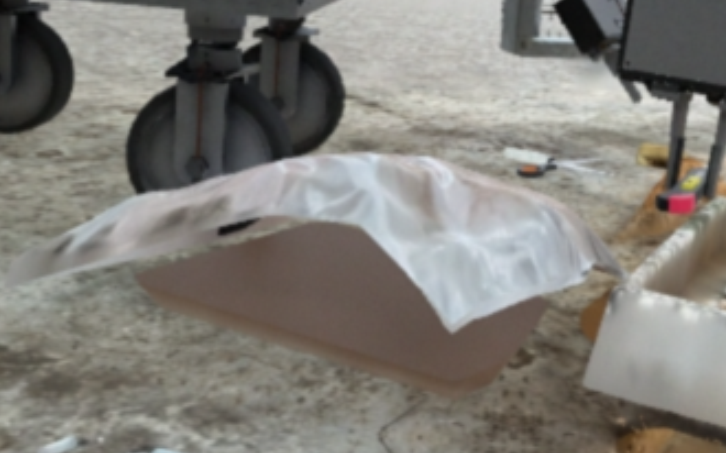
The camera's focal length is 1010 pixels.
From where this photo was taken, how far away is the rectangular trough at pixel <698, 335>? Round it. Its depth is about 71 cm.
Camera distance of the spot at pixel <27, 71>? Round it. It's roughly 131 cm from the lens.
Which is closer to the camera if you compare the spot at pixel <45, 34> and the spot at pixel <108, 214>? Looks like the spot at pixel <108, 214>.
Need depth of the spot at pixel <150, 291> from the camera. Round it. I'd say 85 cm.
